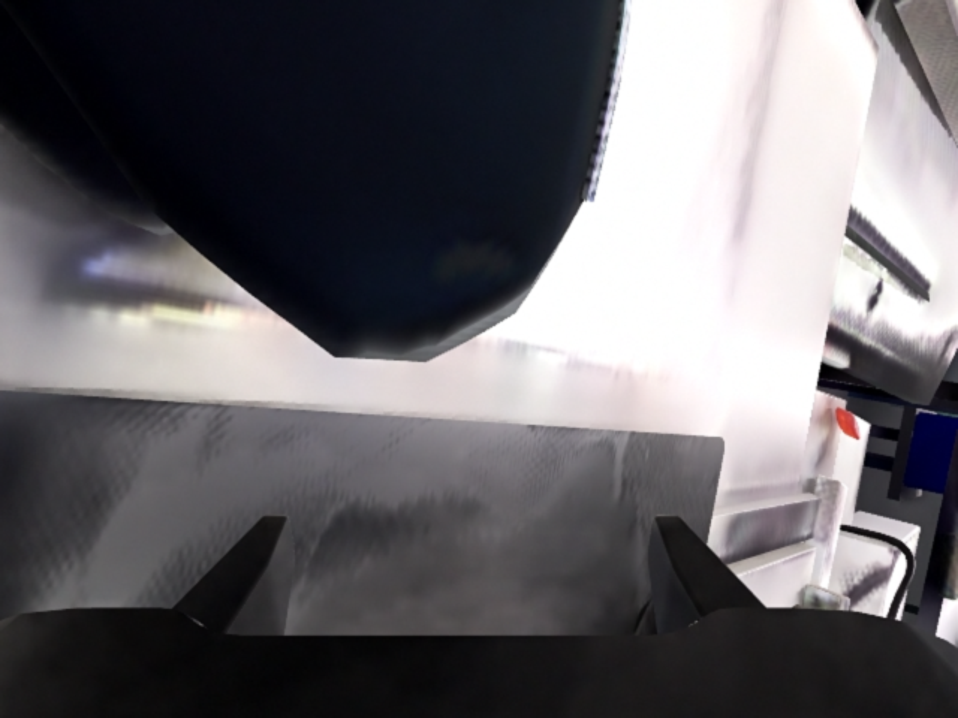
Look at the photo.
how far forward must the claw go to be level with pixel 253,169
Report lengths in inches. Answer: approx. 1.4 in
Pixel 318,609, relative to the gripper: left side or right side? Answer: left
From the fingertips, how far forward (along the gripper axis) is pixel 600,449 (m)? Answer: approx. 0.241 m
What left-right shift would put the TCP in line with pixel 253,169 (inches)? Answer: 1.5 in to the left
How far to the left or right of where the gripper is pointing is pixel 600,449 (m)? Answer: 0.064 m to the right
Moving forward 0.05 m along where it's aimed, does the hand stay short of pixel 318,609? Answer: yes
